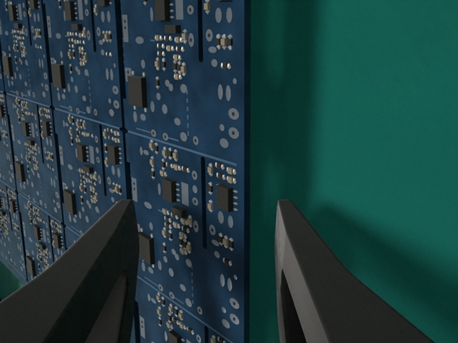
Hey, is the hand aimed at the surface at (x=49, y=43) to within about 2.1 centimeters? Answer yes or no.
Answer:
No
Would the surface at (x=92, y=32) remain out ahead of the end effector after it moves 10 centimeters forward? Answer yes or no.
Answer:
No
How far do I shift left or right to line up with the surface at (x=30, y=48) in centimeters?
Answer:
6.4 centimeters left
Along the direction of approach, how far does the surface at (x=49, y=43) lie ahead of the tips in centimeters?
Answer:
7.5 centimeters
